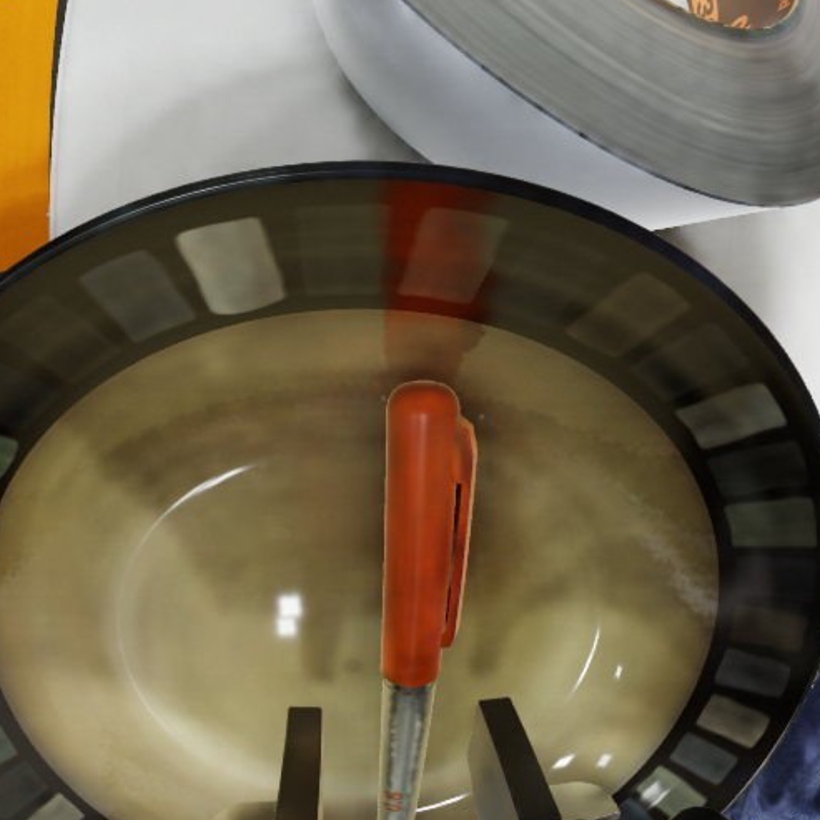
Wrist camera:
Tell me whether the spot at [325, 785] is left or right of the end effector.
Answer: Left.
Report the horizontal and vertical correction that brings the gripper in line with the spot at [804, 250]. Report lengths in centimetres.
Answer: Right 13.0 centimeters and up 11.3 centimeters.
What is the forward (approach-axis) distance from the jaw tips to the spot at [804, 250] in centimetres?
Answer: About 3.3 centimeters.
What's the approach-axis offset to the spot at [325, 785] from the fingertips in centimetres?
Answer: About 1.7 centimeters.
